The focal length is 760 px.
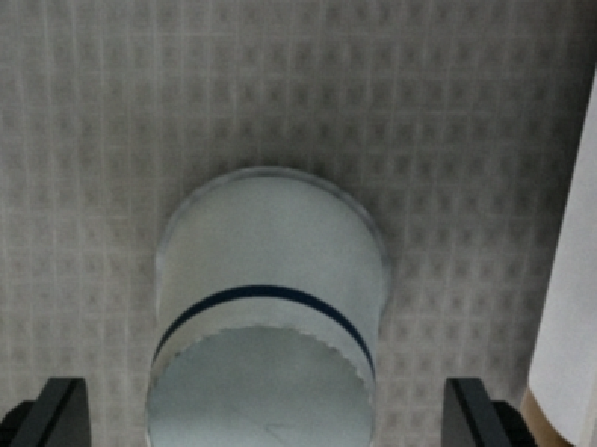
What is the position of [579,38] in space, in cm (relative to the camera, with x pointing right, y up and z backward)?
(8.2, 5.4, -22.1)

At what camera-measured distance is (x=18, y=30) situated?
8.58 inches

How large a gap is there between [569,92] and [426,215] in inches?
2.18

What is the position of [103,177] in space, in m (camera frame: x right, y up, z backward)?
(-0.060, 0.014, -0.232)

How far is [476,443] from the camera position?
14.1 cm

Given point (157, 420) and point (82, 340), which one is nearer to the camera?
point (157, 420)

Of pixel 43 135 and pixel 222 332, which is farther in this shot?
pixel 43 135

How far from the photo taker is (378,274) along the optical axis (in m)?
0.228

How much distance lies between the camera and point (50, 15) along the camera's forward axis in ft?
0.711

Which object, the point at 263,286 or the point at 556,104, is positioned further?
the point at 556,104

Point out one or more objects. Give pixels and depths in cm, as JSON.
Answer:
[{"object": "white cup", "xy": [272, 361], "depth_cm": 16.1}]

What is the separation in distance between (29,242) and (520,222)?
155 millimetres

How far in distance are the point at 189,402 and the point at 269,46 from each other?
0.107 meters

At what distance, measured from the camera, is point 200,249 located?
0.652 feet

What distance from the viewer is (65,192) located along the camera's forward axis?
234 millimetres

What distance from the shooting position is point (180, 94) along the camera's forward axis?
22.5 centimetres

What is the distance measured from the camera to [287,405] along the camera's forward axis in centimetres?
16.5

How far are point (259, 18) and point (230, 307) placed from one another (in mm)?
94
